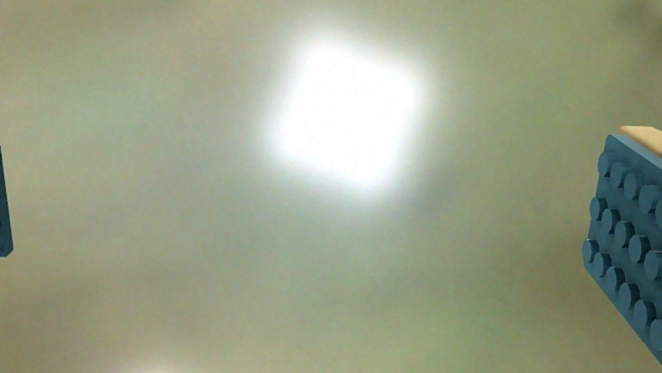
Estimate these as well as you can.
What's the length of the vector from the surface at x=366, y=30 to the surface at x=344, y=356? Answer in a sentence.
The real-world distance between the surface at x=366, y=30 and the surface at x=344, y=356 is approximately 30.7 cm.
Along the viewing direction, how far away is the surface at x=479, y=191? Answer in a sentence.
In this image, the depth of the surface at x=479, y=191 is roughly 62.4 cm.
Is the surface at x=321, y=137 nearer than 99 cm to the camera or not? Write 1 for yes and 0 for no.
1
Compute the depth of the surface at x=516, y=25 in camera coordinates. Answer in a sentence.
Relative to the camera, the surface at x=516, y=25 sits at a depth of 61.2 cm.
